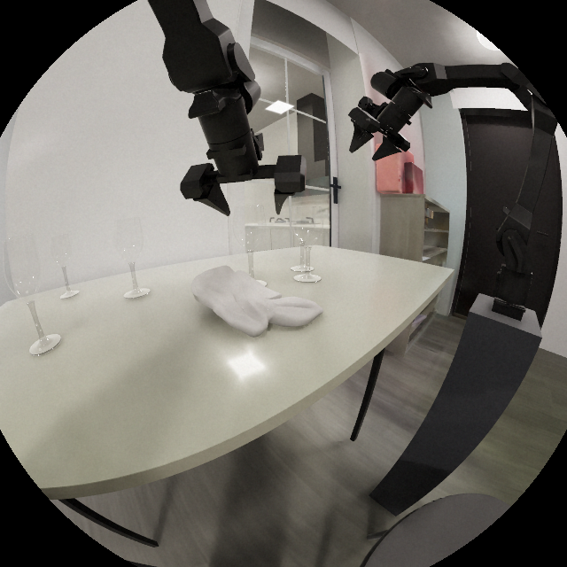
Query: Depth check: is the clear wine glass seen at [252, 229] in front of the white cloth seen at [244, 295] from the camera's point of view? Write 1 for yes and 0 for no.
Result: 0
Query: does the spot at [282, 186] exceed 50 cm in distance from the camera
Write 1 for yes and 0 for no.
Result: 0
Query: camera to the spot at [423, 444] distance pls
Result: 32.3 cm or so.
Query: how far away is the spot at [325, 345] from the camera in this shot
Result: It's about 20.3 cm away.
Query: Guess how far the spot at [174, 290] is from the lens.
Result: That's 36.8 cm.
Query: Find the depth of the spot at [223, 119].
Result: I'd estimate 18.4 cm.
Query: Find the distance between the spot at [417, 436] and the camera.
Result: 33.9 cm from the camera.
Query: What's the depth to the spot at [506, 370]?
Result: Roughly 19.5 cm from the viewpoint.
